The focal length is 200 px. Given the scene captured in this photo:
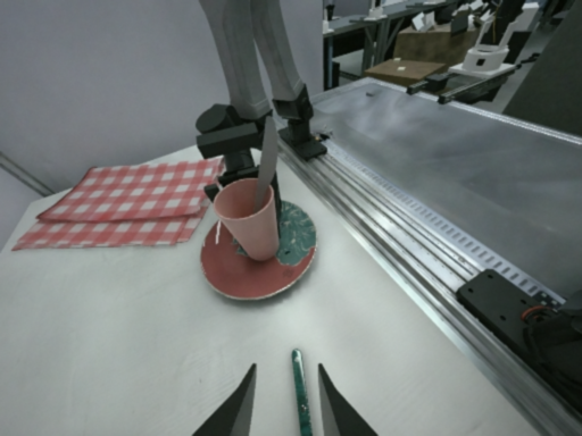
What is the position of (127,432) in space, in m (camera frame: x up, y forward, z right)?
(-0.256, 0.241, -0.195)

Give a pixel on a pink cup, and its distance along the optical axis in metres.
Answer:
[255, 232], 0.287 metres

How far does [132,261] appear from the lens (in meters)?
0.409

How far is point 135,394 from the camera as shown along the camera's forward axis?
26.4 cm

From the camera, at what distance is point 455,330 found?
0.278 m

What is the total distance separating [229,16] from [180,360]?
1.609 feet

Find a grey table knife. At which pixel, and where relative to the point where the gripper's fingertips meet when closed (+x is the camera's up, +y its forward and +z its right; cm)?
[269, 159], offset (19.5, 11.7, -2.5)

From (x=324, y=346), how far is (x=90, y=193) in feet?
2.404

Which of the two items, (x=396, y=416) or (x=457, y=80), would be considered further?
(x=457, y=80)

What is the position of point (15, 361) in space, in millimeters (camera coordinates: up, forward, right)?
(-221, 311, -424)

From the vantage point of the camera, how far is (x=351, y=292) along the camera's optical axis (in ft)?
1.028

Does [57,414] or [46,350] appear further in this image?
[46,350]

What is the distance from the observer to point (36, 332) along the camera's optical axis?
1.108 ft

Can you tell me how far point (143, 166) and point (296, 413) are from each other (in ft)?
2.334

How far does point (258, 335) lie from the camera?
0.291 m

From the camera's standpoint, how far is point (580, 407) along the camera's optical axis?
206 mm

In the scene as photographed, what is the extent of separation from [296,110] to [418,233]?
38.4 centimetres

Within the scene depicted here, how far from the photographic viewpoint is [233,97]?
0.373 m

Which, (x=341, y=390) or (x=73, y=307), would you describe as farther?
(x=73, y=307)
